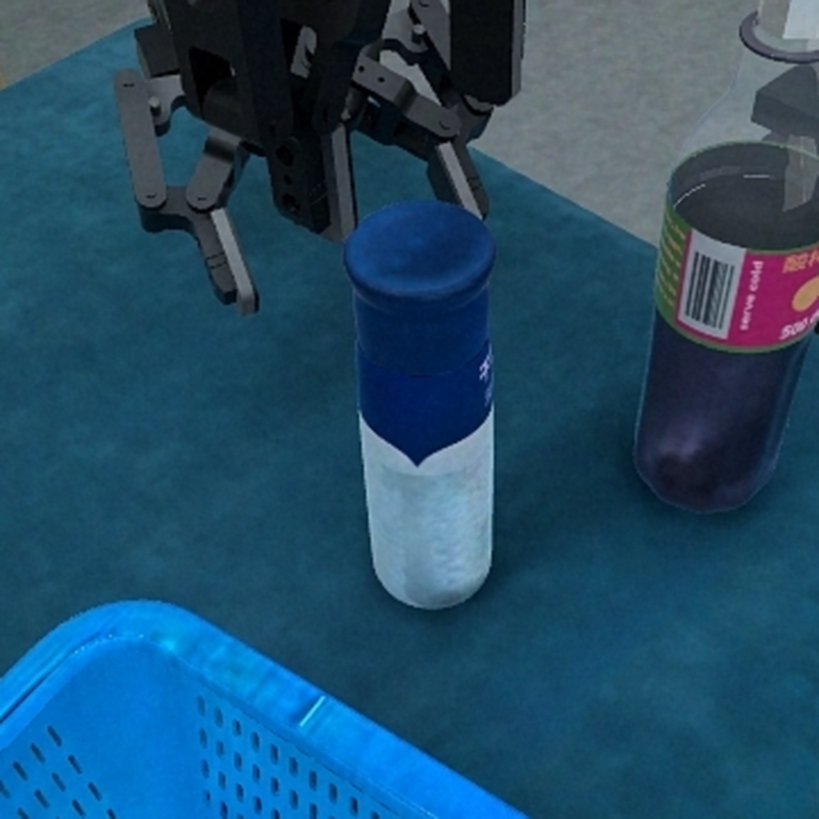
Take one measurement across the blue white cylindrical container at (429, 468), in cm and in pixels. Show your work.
True size ≈ 4.9 cm
Opposite edges: (364, 468), (493, 468)
Apparent size = 493 - 364 = 129 px
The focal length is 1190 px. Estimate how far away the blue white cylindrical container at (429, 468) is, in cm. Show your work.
Depth = focal length · true size / apparent size = 1190 · 4.9 / 129 = 45.2 cm
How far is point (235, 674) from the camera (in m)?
0.360
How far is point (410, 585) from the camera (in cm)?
48.1
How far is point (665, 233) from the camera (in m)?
0.427
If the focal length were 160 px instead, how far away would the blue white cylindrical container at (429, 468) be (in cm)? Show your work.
Depth = focal length · true size / apparent size = 160 · 4.9 / 129 = 6.1 cm
